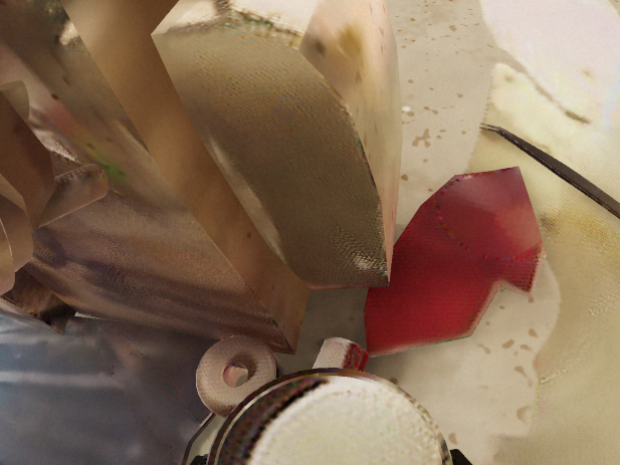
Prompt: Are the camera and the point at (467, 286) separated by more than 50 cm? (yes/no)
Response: no

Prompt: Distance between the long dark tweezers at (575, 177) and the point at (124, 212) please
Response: 24.4 cm

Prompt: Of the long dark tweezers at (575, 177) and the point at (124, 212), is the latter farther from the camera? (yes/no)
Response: no

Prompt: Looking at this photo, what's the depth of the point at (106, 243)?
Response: 14.9 cm

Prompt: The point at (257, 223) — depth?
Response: 15.5 cm

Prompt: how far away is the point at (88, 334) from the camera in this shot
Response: 23.0 cm

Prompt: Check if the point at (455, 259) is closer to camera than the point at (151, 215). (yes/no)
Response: no

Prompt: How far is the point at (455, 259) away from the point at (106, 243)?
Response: 16.6 cm

